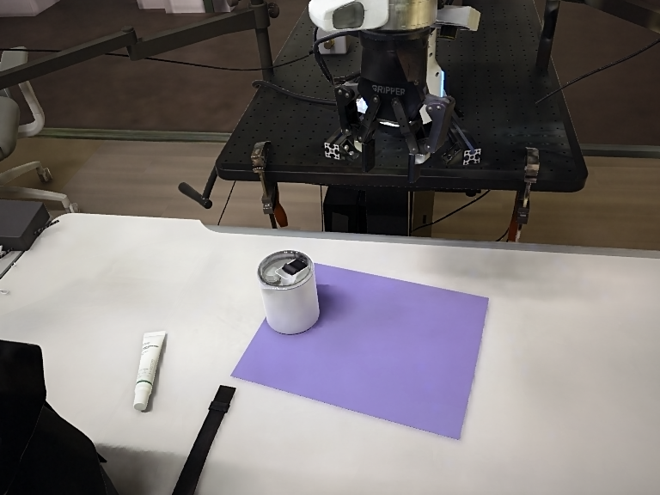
Which sits in front relative to the camera, the purple mat at (430, 358) or the surface at (456, 247)? Answer: purple mat at (430, 358)
Tell me the distance from the viewpoint to the white cup at (290, 320). I need it in centimeters. Answer: 84.6
closer to camera: the white tube at (147, 374) or the surface at (247, 152)? Answer: white tube at (147, 374)
Between the surface at (316, 198) and the thermos cup lid at (278, 265), what's closest to the camera? Answer: thermos cup lid at (278, 265)
